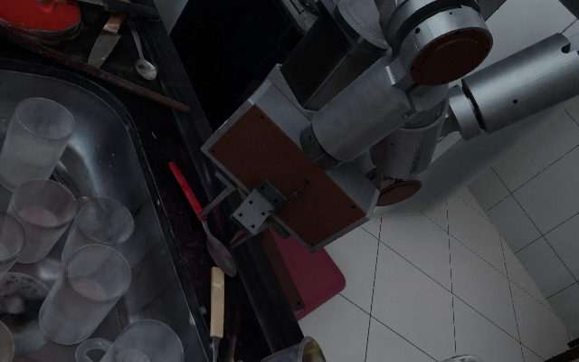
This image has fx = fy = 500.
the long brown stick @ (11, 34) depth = 65.8 cm
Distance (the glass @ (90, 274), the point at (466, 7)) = 50.4 cm
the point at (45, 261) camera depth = 63.8 cm
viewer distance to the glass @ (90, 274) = 60.1 cm
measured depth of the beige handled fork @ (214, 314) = 58.4 cm
